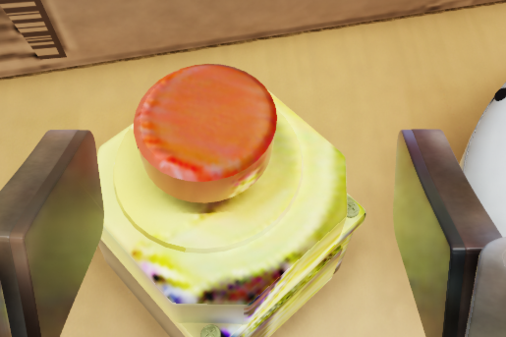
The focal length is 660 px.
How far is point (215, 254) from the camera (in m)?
0.190
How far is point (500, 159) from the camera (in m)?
0.212
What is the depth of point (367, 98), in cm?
30.7
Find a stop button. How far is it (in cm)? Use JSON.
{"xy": [237, 219], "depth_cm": 19.4}
